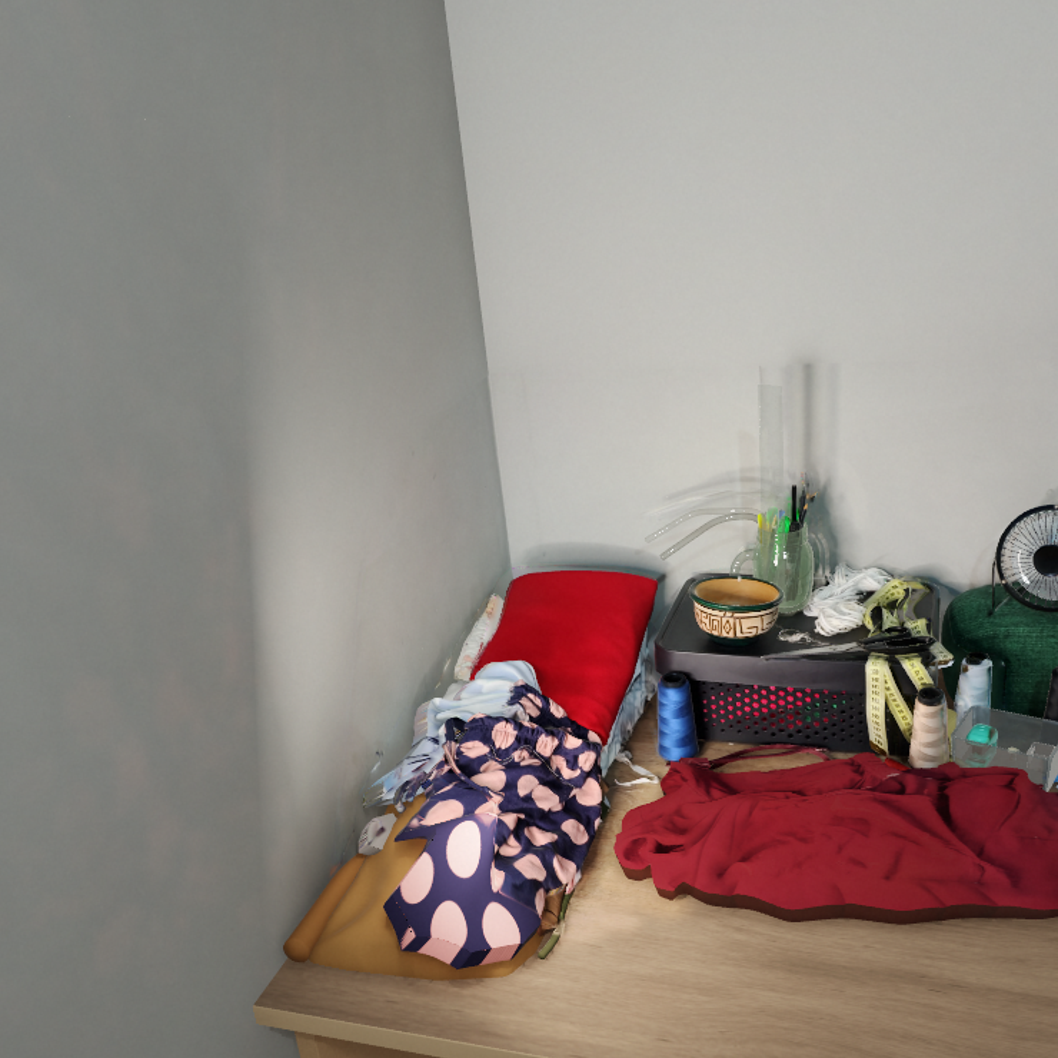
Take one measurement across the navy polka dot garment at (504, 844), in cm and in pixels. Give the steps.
Real span ≈ 22.1 cm
Edge pixels: (411, 777), (569, 892)
Span in pixels = √((569 - 411)² + (892 - 777)²) = 195 px
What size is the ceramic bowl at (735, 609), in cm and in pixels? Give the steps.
Real span ≈ 10.7 cm
Edge pixels: (694, 612), (777, 612)
Span in pixels = 777 - 694 = 83 px
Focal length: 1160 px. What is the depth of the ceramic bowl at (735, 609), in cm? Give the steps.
Depth = focal length · real span / span in pixels = 1160 · 10.7 / 83 = 149.5 cm
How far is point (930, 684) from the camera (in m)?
1.423
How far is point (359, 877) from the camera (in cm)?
131.2
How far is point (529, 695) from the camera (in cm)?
139.0
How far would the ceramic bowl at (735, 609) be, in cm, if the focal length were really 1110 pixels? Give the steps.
Depth = focal length · real span / span in pixels = 1110 · 10.7 / 83 = 143.1 cm
